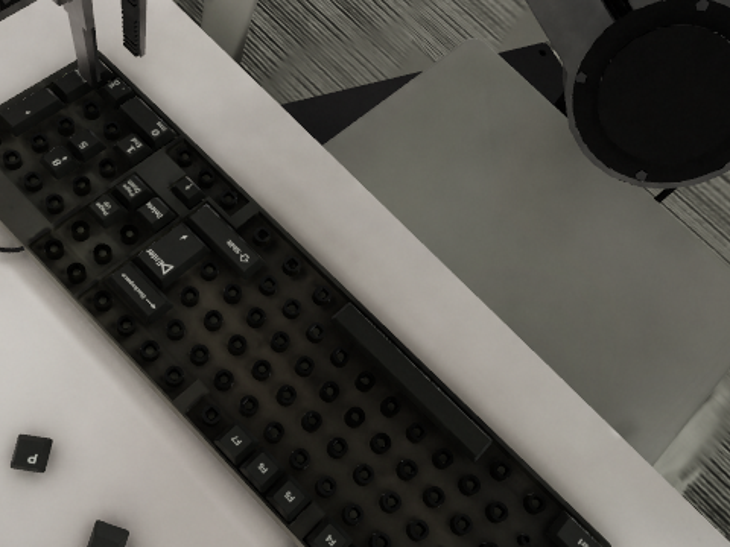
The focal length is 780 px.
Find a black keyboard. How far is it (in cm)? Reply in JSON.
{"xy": [107, 186], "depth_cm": 47.8}
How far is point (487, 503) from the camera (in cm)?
43.6
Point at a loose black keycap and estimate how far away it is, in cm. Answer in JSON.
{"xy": [25, 453], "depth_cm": 40.7}
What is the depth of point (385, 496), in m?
0.423
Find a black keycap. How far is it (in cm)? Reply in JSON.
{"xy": [117, 90], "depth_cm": 50.3}
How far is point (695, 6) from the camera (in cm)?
23.2
